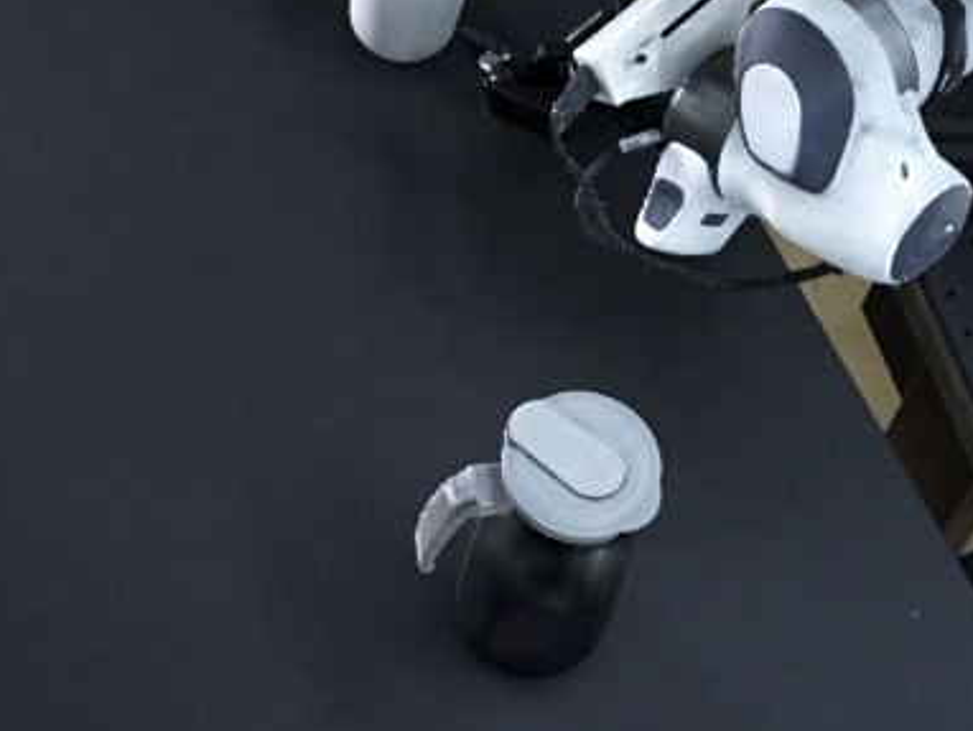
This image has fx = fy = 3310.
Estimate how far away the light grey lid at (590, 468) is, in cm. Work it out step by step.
Real span ≈ 8.7 cm
Opposite edges: (501, 468), (659, 468)
Span in the image = 659 - 501 = 158 px
Distance = focal length · real span / span in the image = 3310 · 8.7 / 158 = 182.3 cm
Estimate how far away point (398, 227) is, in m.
2.12
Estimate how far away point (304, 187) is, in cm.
211.6
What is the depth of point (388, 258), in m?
2.10
